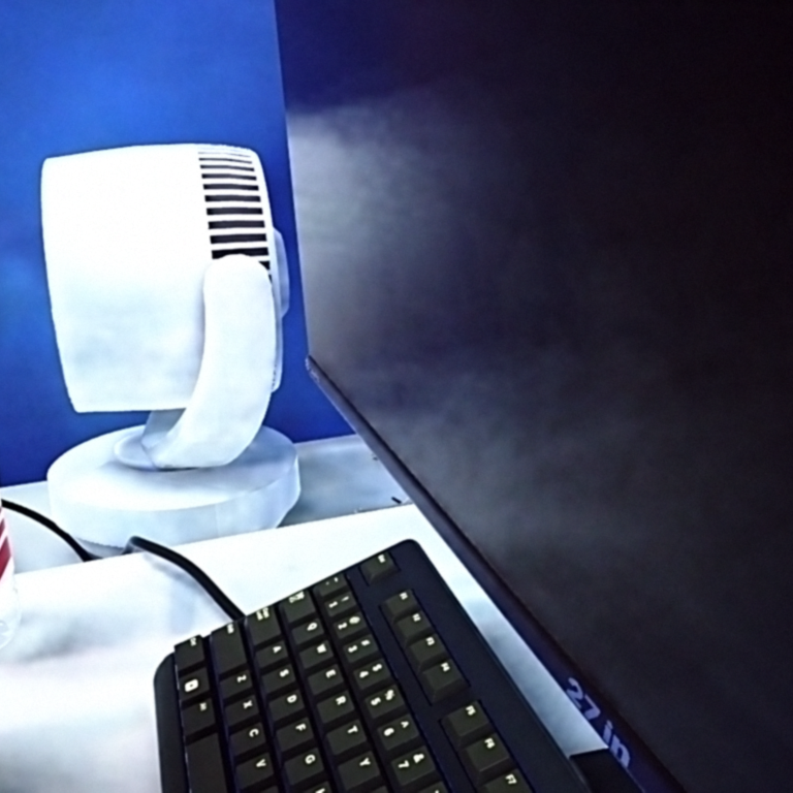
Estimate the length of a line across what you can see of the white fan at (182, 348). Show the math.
Actual span: about 15.3 cm
Edges: (60, 355), (282, 343)
Span in pixels = sqrt((282 - 60)^2 + (355 - 343)^2) = 222 px
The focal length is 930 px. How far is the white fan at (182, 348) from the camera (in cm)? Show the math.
Distance from the camera = focal length * actual span / span in pixels = 930 * 15.3 / 222 = 64.1 cm
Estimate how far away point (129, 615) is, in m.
0.53
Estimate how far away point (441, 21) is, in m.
0.24
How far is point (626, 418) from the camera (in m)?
0.18
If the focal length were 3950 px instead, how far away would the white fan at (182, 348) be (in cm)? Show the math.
Distance from the camera = focal length * actual span / span in pixels = 3950 * 15.3 / 222 = 272.2 cm
